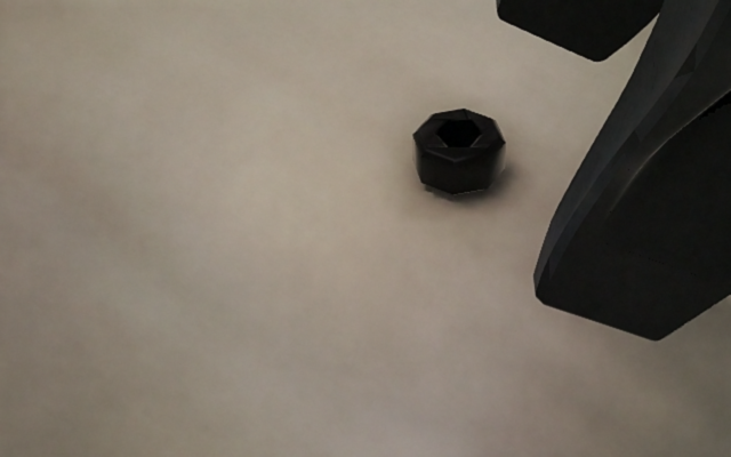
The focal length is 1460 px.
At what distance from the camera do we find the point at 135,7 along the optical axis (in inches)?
14.05

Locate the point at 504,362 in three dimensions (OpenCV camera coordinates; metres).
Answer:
(0.026, 0.025, 0.268)

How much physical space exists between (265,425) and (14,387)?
0.157ft

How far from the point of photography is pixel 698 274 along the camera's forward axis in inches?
7.30

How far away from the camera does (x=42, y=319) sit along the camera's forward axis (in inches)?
11.04

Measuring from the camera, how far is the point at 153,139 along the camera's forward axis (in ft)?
1.047

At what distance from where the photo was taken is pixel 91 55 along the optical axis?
0.343m

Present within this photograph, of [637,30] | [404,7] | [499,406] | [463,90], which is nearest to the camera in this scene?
[637,30]

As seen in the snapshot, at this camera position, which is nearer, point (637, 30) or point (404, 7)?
point (637, 30)

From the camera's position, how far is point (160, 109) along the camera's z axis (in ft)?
1.073

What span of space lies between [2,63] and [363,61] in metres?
0.085

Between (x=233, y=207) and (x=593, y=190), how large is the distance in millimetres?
139

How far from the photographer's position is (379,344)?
272 millimetres

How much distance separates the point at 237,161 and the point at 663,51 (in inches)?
6.44

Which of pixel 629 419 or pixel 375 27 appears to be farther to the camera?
pixel 375 27

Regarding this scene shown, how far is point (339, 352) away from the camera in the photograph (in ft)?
0.890

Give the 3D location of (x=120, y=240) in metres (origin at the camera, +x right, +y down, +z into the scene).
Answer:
(-0.050, 0.002, 0.296)
